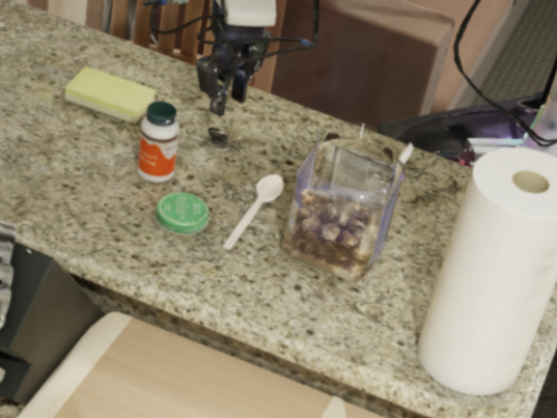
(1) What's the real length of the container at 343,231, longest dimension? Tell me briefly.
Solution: Estimated 0.20m.
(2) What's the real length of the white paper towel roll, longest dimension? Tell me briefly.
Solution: Estimated 0.31m.
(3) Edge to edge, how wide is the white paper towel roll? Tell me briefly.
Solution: About 0.13m across.
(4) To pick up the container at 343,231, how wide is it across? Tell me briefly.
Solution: Best guess: 0.14m.
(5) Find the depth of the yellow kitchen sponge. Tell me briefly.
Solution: Close to 1.85m.
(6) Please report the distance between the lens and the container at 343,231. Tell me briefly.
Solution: That's 1.61m.
